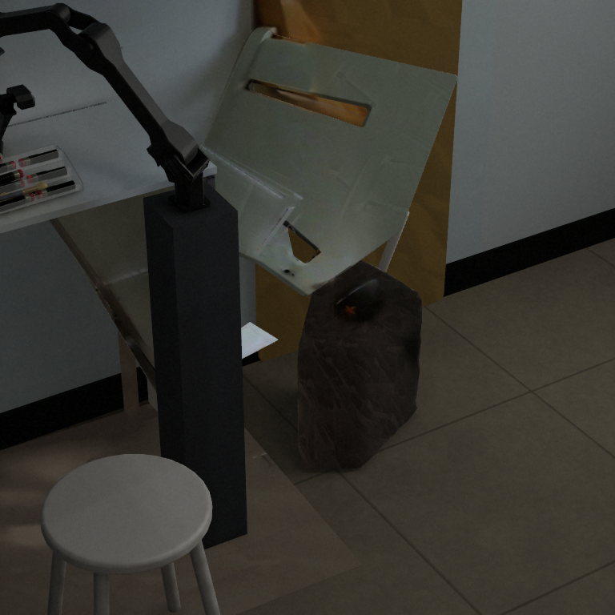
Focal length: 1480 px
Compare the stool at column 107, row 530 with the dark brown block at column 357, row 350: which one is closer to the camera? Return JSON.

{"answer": "stool"}

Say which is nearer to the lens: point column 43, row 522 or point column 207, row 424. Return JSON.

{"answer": "point column 43, row 522"}

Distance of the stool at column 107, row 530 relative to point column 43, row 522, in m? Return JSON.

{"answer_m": 0.12}

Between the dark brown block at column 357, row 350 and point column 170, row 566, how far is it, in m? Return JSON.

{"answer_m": 0.67}

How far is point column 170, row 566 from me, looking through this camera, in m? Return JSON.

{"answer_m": 3.05}

